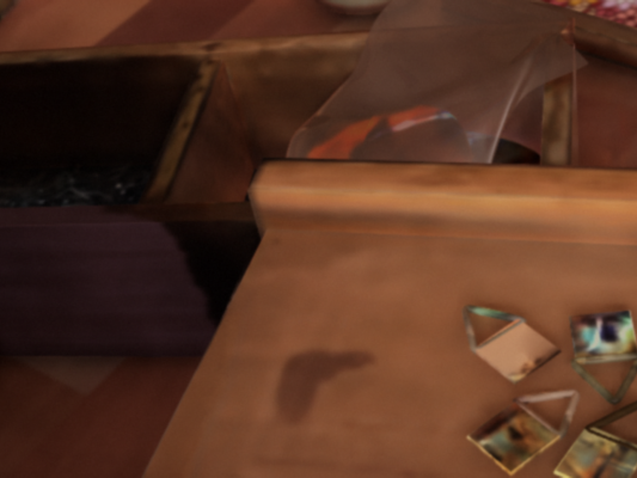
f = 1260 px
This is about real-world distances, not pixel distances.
> What is the direct line distance between point (146, 331) and point (194, 298)? Use a full sentence.
Measured point to point, point (146, 331) and point (194, 298) are 0.029 meters apart.
> What is the depth separation between point (194, 298) and point (126, 85), the farther of the two? Use a full sentence.
Compared with point (194, 298), point (126, 85) is farther from the lens by 0.067 meters.
> At what distance from the camera does point (525, 455) appear? Use a full sentence.
Along the camera's viewing axis, point (525, 455) is 0.272 meters out.
> Can you estimate how far point (604, 60) is from point (126, 85)? Use a full sentence.
The distance separating point (126, 85) and point (604, 60) is roughly 0.211 meters.
> Give me the depth of point (146, 331). Use a full sentence.
The distance between the camera and point (146, 331) comes out to 0.461 meters.
> Distance of point (604, 60) from camera < 1 meter? True or false?
true
